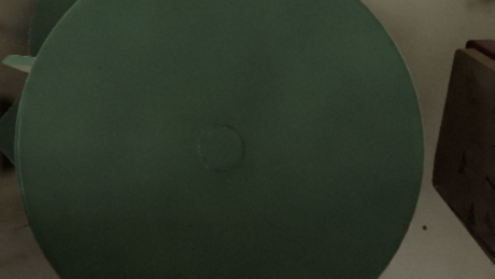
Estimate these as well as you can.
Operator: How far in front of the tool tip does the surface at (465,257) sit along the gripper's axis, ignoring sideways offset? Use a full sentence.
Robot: Ignoring sideways offset, the surface at (465,257) is ahead of the fingertips along the approach axis by 0.037 m.
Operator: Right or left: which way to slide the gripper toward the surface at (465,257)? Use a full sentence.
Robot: To center on the surface at (465,257), the arm must translate right.
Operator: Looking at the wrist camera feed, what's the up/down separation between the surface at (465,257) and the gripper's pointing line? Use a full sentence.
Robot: The up/down move of the end effector in its own frame that lines it up with the surface at (465,257) is 0.059 m down.
